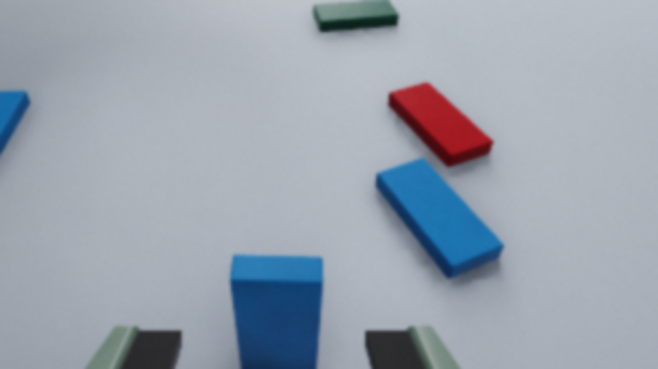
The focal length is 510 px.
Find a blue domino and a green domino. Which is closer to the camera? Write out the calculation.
Blue domino: at (443, 207), depth ~ 17.5 cm
Green domino: at (383, 15), depth ~ 28.0 cm
Compare the depths: 17.5 < 28.0
Answer: blue domino
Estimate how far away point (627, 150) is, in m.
0.21
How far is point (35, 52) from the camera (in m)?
0.27
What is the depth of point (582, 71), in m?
0.25
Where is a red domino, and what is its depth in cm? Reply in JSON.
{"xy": [434, 131], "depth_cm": 20.6}
